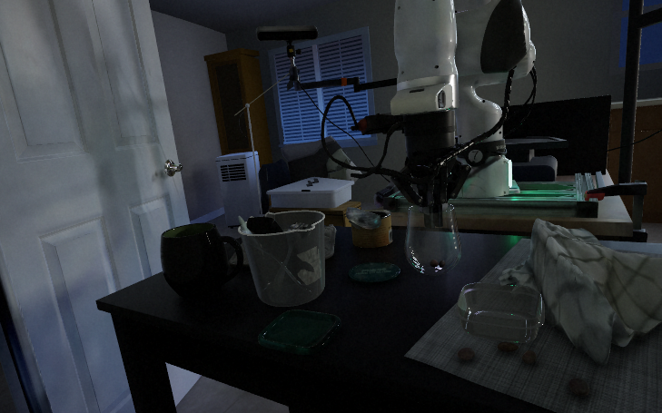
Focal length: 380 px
How much extra distance from the camera does the point at column 415, row 189 have compared with the point at column 604, row 388 (cm)? Digits only. 85.1
How far is the open can at column 365, row 233 from where the picture was taken (cm)? Digits only. 77.6
How much more depth does the small clear container at column 525, row 315 have than the checkered dish towel at column 590, row 280 (cm)? Digits only. 7.1
For the clear measuring cup at column 288, row 260 and the point at column 583, row 145, whose distance to the camera is larger? point at column 583, row 145
Is the clear stemless glass at column 433, row 255 more remote from the camera than the point at column 591, row 106? (yes/no) No.
